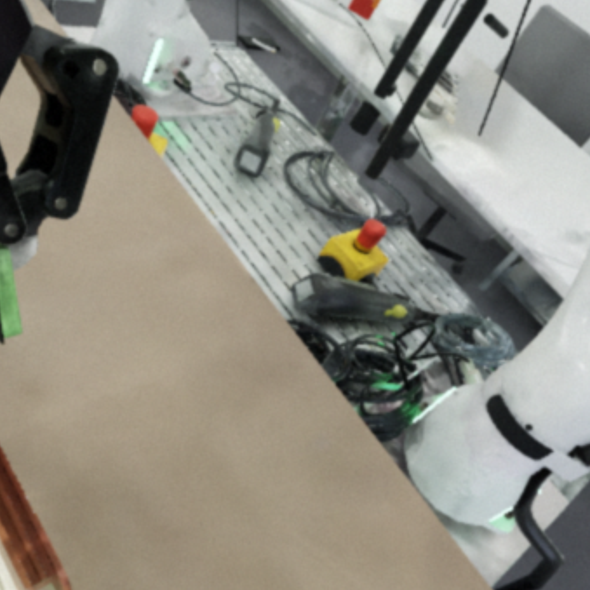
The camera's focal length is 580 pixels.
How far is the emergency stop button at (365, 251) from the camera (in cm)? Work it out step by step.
Real span ~ 9.9 cm
Opposite edges: (328, 240), (388, 258)
Span in pixels = sqrt((388 - 328)**2 + (258 - 240)**2) = 63 px
Distance from the camera = focal length * real span / span in pixels = 580 * 9.9 / 63 = 91.1 cm
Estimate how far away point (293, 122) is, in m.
1.139
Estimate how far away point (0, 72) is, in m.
0.176
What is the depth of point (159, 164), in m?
0.687
